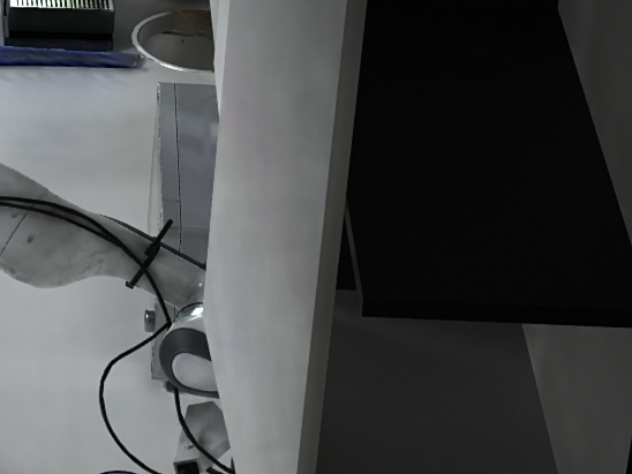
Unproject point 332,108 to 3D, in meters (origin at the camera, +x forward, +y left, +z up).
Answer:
(2.774, -0.014, 0.105)

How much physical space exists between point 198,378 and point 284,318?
3.169 feet

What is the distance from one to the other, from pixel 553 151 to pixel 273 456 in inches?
14.98

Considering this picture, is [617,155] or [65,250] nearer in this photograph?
[617,155]

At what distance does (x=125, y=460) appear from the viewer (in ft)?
14.656

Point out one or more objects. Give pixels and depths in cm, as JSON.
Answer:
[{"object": "cabinet door", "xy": [290, 255], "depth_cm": 298.2}, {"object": "blue mat", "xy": [65, 59], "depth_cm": 547.2}]

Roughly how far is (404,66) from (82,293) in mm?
1667

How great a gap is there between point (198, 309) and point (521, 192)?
1.021 metres

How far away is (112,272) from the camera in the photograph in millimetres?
4069

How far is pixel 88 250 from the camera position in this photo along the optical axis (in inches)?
157.25

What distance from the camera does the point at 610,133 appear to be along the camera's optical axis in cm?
309.0

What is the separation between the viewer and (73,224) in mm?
3982

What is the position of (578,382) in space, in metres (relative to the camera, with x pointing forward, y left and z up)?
(3.192, -0.247, -0.137)

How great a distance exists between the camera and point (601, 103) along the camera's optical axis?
10.303 feet

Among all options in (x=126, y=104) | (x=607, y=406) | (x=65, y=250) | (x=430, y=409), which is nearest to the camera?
(x=607, y=406)

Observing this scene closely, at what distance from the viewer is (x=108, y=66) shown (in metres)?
5.475

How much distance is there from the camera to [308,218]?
2.887 meters

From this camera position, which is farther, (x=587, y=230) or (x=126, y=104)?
(x=126, y=104)
